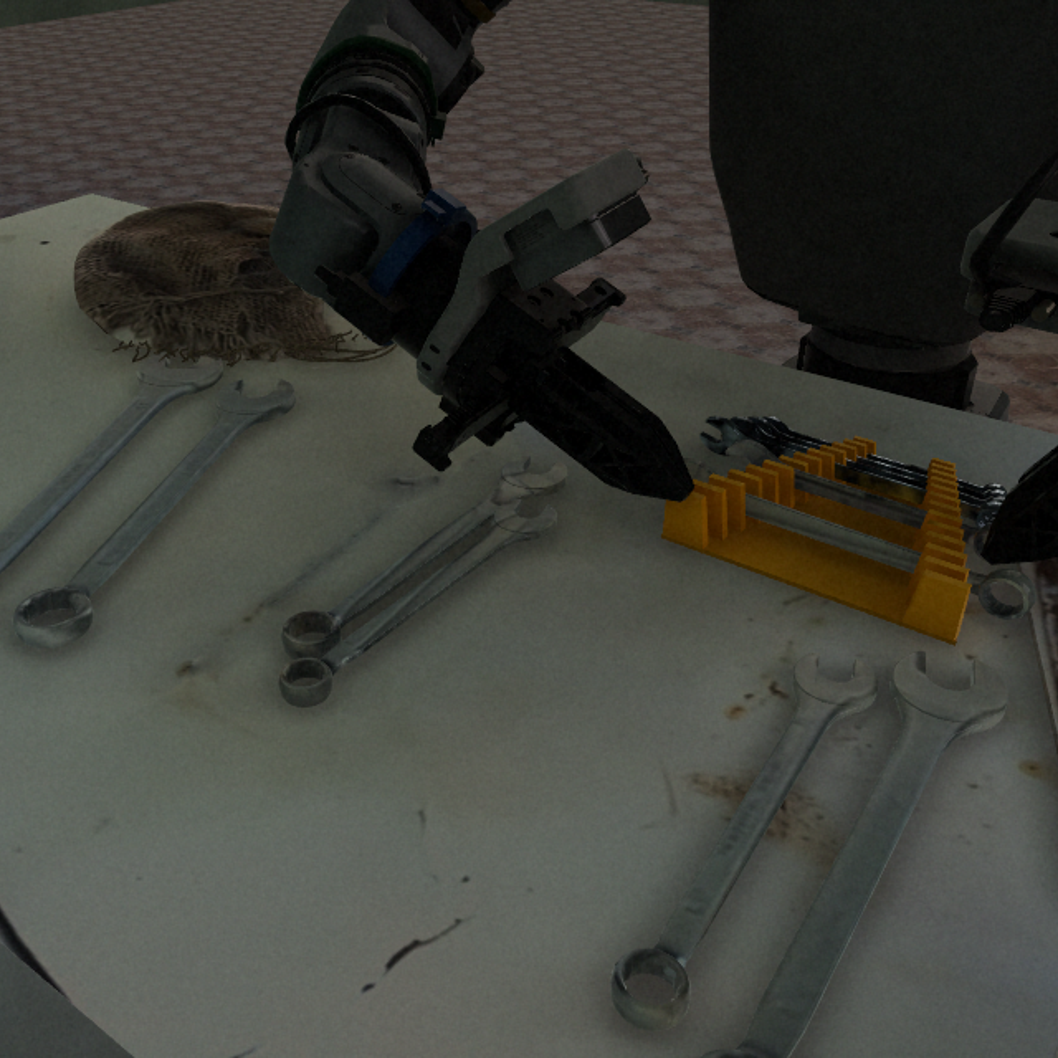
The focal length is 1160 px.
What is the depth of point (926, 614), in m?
0.411
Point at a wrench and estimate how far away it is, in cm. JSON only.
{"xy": [156, 503], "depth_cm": 51.1}
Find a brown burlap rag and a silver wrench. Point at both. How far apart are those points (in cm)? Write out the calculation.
Brown burlap rag: at (185, 255), depth ≈ 71.0 cm
Silver wrench: at (819, 486), depth ≈ 47.6 cm
Offset across the image ≈ 33.2 cm
Depth offset = 71.0 - 47.6 = 23.4 cm
Distance = sqrt(offset across the image^2 + depth offset^2) = sqrt(33.2^2 + 23.4^2) = 40.6 cm
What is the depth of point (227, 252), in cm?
71.4
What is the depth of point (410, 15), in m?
0.595
